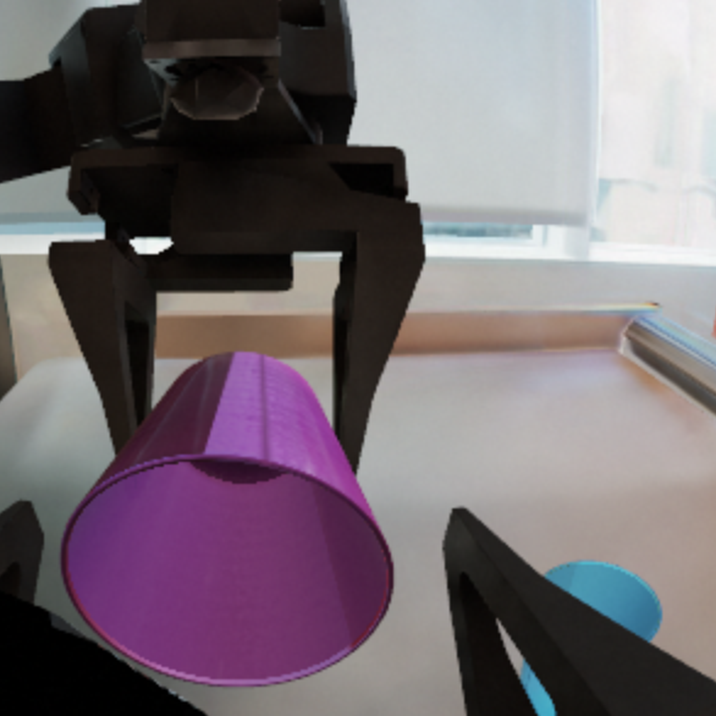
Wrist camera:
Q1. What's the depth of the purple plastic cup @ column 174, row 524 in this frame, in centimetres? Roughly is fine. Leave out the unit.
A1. 17

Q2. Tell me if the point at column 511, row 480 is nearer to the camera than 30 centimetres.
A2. nope

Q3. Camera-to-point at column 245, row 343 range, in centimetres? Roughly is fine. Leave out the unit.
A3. 83

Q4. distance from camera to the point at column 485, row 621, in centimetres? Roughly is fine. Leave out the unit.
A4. 12

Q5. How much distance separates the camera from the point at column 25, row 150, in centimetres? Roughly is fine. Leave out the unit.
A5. 40

